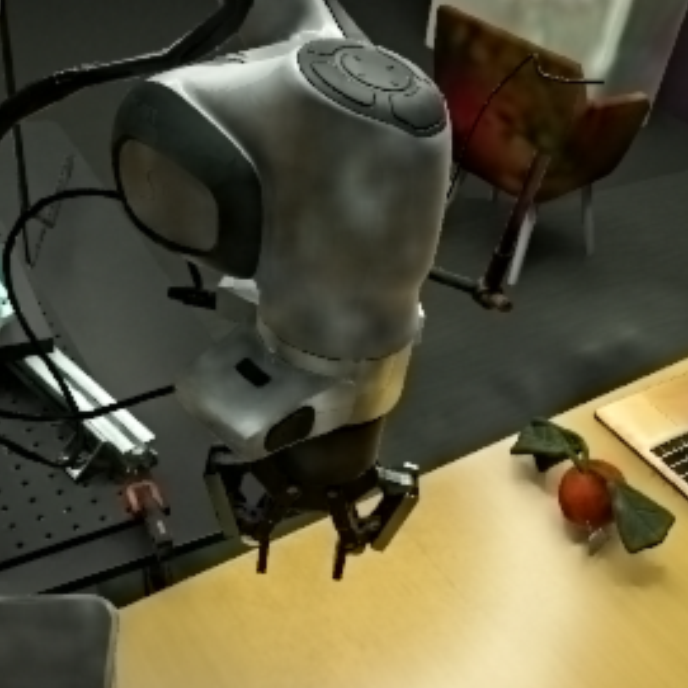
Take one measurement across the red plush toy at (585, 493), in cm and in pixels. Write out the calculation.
Actual span ≈ 7.9 cm
Endpoints: (566, 517), (610, 464)
Apparent span = √((610 − 566)² + (517 − 464)²) = 69 px
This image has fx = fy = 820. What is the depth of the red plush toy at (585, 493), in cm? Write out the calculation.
Distance from the camera = focal length × actual span ÷ apparent span = 820 × 7.9 ÷ 69 = 93.9 cm
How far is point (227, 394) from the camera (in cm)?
41.9
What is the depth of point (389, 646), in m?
0.788
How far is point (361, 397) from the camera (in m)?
0.443
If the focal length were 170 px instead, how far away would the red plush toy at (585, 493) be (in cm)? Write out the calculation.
Distance from the camera = focal length × actual span ÷ apparent span = 170 × 7.9 ÷ 69 = 19.5 cm
